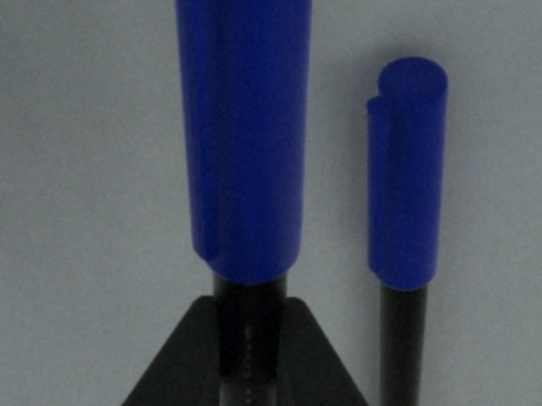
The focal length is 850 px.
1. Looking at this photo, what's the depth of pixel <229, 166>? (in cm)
8.4 centimetres
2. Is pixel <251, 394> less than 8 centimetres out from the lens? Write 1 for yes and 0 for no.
0
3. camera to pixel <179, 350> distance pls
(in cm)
9.5 centimetres
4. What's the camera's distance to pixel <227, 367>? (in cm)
11.6 centimetres
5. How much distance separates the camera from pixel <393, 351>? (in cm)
17.2 centimetres
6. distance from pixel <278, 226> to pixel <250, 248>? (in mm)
4 millimetres
